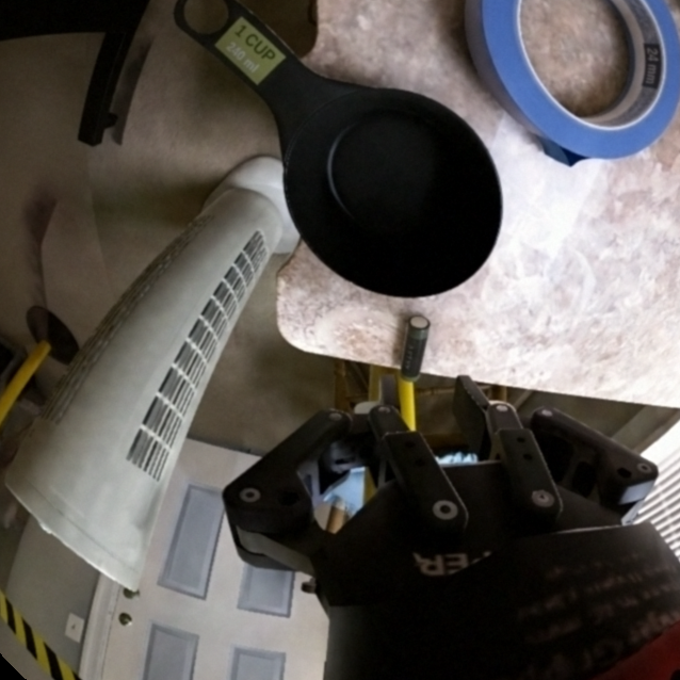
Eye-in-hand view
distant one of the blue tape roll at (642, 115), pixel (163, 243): Pixel (163, 243).
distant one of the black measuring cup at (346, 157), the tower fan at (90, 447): The tower fan.
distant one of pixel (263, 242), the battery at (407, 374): Pixel (263, 242).
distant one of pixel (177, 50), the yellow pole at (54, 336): The yellow pole at (54, 336).
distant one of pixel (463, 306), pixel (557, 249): Pixel (463, 306).
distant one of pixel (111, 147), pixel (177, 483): Pixel (177, 483).
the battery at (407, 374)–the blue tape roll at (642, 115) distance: 206 mm.
